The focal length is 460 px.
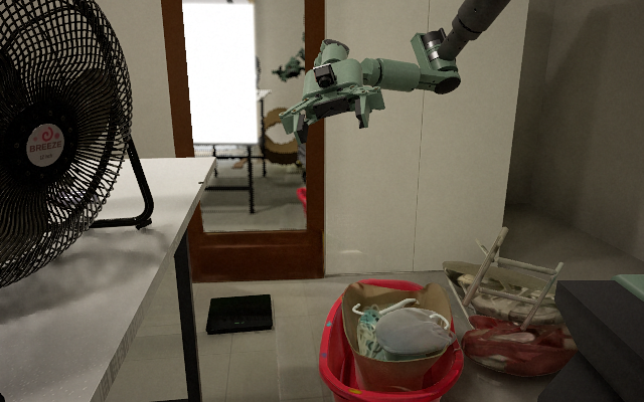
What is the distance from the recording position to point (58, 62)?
37.6cm

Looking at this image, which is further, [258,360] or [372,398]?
[258,360]

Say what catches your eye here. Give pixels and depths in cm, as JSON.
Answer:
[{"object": "black box", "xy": [258, 315], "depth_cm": 190.1}, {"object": "black tube stand", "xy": [142, 182], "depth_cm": 58.3}]

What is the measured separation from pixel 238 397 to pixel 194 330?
495 mm

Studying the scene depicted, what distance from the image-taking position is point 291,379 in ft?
5.082

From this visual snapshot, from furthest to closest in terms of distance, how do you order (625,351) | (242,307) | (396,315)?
1. (242,307)
2. (396,315)
3. (625,351)

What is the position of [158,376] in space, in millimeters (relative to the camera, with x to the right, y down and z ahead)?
(-562, 603, 1565)

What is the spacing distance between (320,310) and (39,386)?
5.682ft

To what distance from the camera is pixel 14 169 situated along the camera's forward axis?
370mm

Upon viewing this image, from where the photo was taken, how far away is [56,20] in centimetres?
37.1

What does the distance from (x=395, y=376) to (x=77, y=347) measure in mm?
1159

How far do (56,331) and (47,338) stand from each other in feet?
0.033

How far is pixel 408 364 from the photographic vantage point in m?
1.296

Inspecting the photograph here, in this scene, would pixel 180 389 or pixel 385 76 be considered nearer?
pixel 385 76

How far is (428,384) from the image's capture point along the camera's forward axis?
4.976 ft

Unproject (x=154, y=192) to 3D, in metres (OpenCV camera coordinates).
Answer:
(-0.287, -0.015, 0.779)

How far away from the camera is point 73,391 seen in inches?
11.84

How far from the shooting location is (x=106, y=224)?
1.899ft
